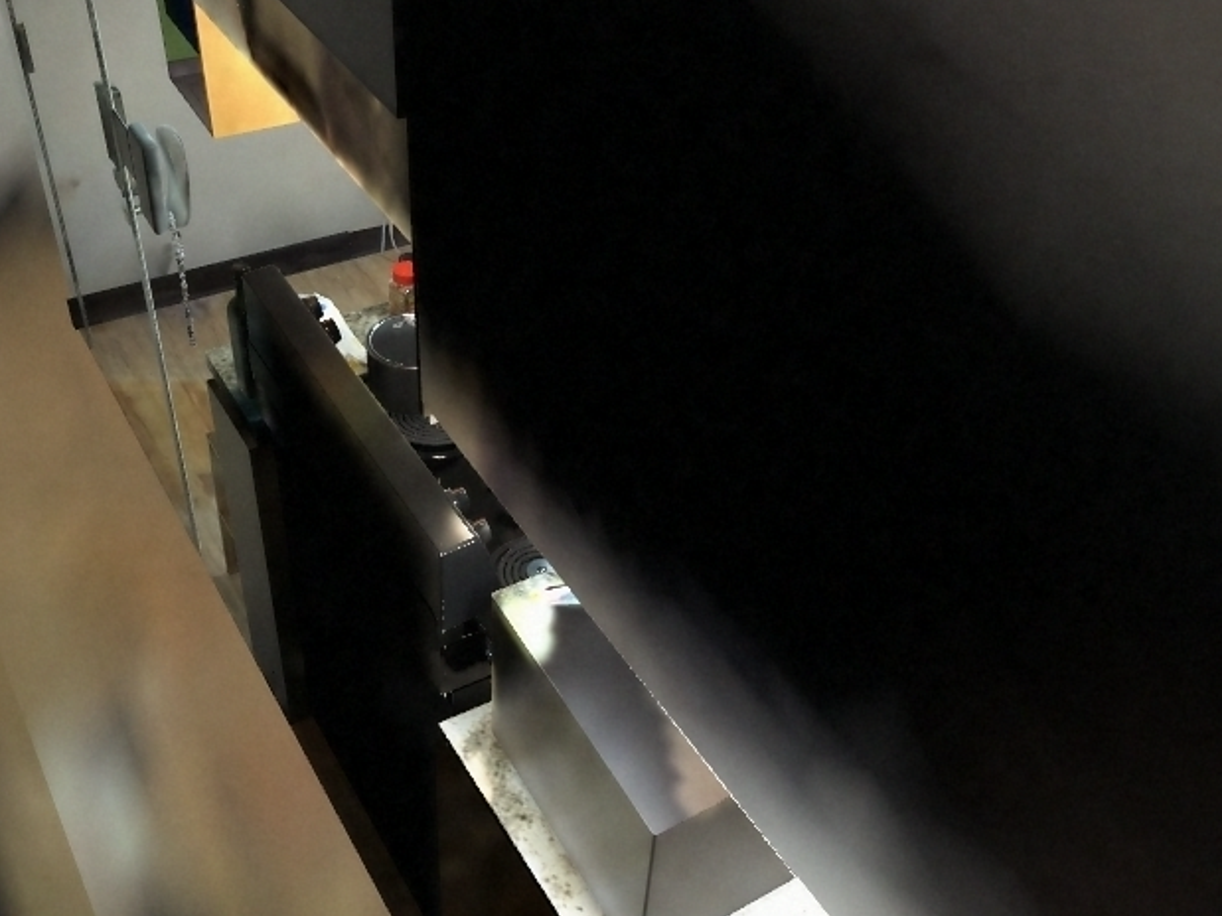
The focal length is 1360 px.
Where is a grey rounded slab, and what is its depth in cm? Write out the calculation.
Pixel: (168, 147)
Edge pixels: (168, 124), (183, 226)
Size in the image = sqrt((183 - 168)^2 + (226 - 124)^2) = 103 px
True size: about 19.3 cm
Distance = focal length * true size / size in the image = 1360 * 19.3 / 103 = 254.8 cm
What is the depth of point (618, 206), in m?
1.058
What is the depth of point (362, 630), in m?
2.388
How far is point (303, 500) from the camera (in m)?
2.465
